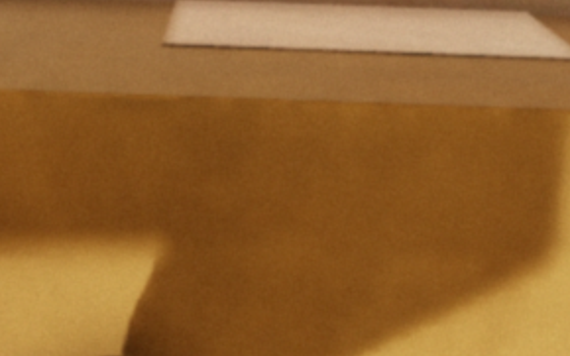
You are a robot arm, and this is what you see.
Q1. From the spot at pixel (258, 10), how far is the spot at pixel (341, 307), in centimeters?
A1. Roughly 5.4 centimeters.

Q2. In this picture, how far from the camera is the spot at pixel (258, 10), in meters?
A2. That's 0.151 meters.

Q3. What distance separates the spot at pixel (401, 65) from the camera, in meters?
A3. Around 0.124 meters.

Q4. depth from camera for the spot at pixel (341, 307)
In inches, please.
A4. 4.3 inches from the camera.

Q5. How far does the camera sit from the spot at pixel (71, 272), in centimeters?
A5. Roughly 10.9 centimeters.

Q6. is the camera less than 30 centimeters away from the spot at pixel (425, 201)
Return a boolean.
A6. true

